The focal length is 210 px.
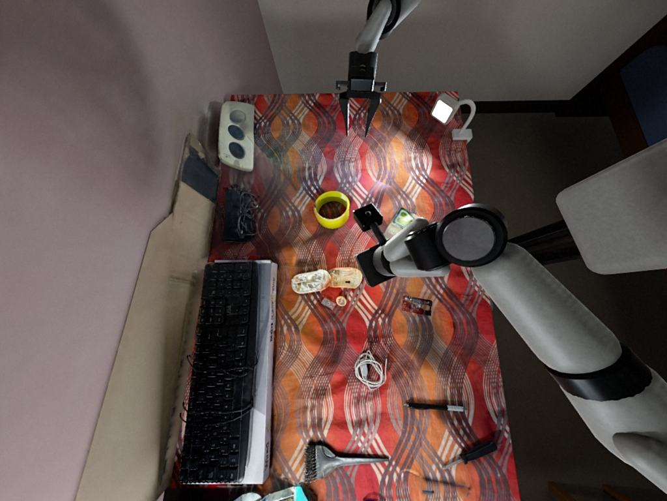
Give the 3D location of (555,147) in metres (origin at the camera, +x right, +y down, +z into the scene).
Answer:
(1.553, -0.721, 1.462)

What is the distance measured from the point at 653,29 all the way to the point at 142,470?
101.17 inches

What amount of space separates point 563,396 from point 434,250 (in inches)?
62.13

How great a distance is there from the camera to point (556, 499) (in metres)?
1.009

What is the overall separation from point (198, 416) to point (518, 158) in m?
2.106

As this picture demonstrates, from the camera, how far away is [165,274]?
0.467 meters

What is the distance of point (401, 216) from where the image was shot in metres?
0.577

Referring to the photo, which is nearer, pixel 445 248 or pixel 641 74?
pixel 445 248

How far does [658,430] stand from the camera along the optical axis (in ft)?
0.532

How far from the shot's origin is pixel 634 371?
0.171m

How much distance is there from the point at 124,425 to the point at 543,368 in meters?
1.738

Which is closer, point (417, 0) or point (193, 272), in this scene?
point (417, 0)

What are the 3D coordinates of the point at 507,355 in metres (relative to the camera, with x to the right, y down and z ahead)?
(0.965, 0.581, 1.163)

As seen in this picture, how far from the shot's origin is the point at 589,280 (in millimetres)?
1243

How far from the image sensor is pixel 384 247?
33.2 cm

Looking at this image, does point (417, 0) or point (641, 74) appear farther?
point (641, 74)

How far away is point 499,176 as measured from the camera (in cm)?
142.3

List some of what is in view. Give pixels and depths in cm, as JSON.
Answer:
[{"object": "cardboard sheet", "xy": [161, 296], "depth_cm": 45.7}, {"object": "white keyboard box", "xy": [258, 436], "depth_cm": 45.5}, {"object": "white mouse shell", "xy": [320, 276], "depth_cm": 55.0}, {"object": "black keyboard", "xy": [211, 434], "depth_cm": 44.3}, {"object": "yellow ring", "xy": [327, 197], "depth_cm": 59.0}, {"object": "black bristle brush", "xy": [320, 464], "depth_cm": 45.4}]
